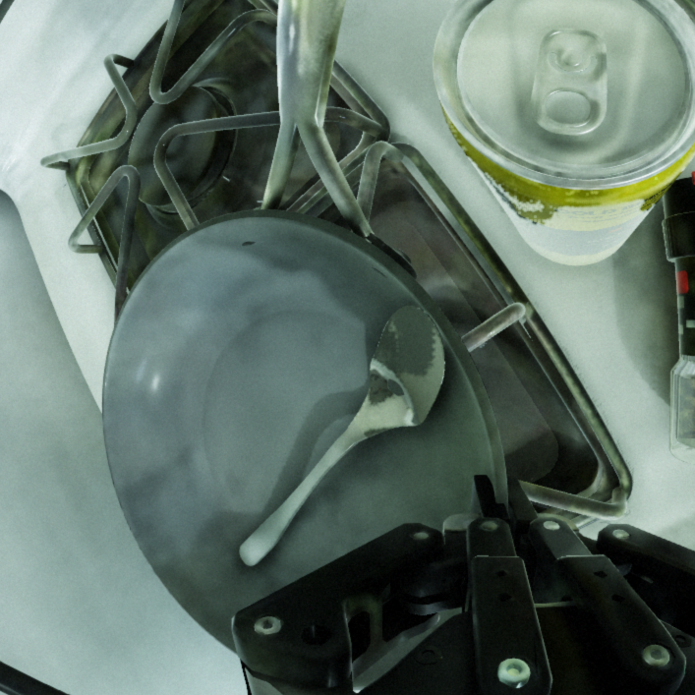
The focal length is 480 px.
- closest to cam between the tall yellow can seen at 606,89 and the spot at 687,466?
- the tall yellow can seen at 606,89
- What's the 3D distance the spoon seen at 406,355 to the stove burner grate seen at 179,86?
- approximately 8.5 inches
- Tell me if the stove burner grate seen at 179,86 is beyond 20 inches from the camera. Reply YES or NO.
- NO
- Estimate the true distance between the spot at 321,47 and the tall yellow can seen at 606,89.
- approximately 3.6 inches
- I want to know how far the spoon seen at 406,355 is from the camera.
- approximately 6.9 inches
